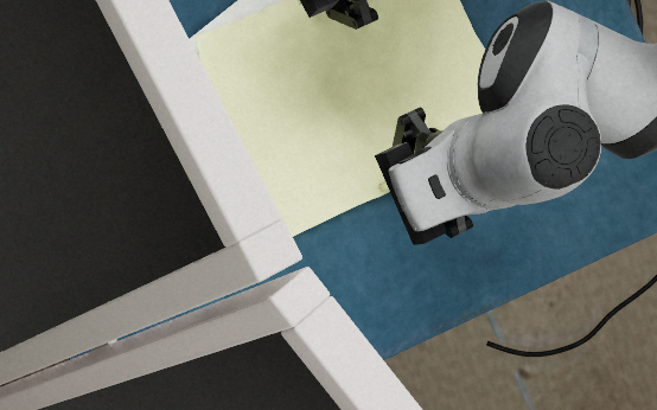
farther-by the white paper sheets at (247, 6) vs the spot at (221, 148) = 1.11 m
the white paper sheets at (247, 6) distance from the spot at (390, 347) = 0.36 m
true distance the spot at (221, 148) to the spot at (587, 84) = 0.91 m
the spot at (289, 340) depth value = 1.05 m
